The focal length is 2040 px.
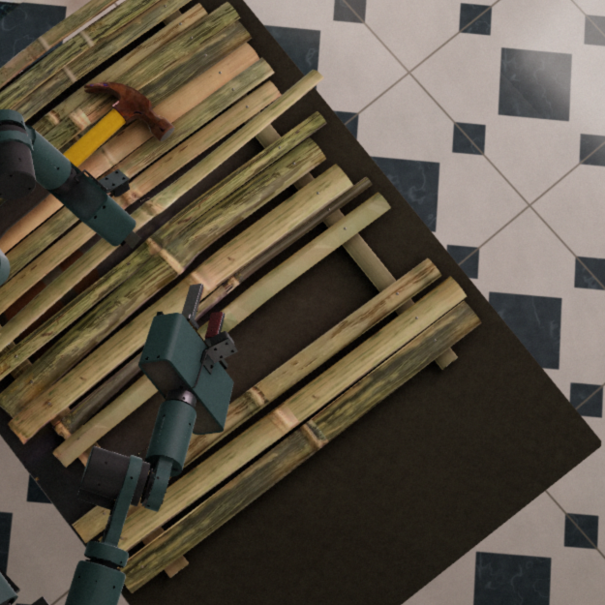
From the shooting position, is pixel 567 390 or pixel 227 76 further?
pixel 567 390

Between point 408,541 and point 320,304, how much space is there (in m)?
0.343

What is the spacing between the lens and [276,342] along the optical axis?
2.770 metres

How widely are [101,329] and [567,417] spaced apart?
64.3 centimetres

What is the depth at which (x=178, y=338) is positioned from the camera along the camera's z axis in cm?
247.7

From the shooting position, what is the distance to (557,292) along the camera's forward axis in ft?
10.991

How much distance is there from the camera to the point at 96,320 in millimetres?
2724

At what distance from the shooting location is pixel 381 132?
3393 mm

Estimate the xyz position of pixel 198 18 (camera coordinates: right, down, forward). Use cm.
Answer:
(-14.4, -39.5, 284.6)

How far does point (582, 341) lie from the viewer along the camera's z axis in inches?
131.24

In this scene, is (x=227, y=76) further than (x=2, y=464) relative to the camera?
No

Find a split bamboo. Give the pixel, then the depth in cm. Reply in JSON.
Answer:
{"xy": [286, 226], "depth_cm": 277.8}

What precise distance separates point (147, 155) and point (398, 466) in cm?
54.5

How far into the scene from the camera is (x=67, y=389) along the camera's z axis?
269.5 centimetres

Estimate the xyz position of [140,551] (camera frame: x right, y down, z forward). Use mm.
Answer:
(-211, 325, 2664)

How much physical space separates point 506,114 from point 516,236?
0.212 metres

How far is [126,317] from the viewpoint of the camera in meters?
2.738

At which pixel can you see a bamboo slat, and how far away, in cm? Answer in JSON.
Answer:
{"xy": [213, 158], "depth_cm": 269.0}
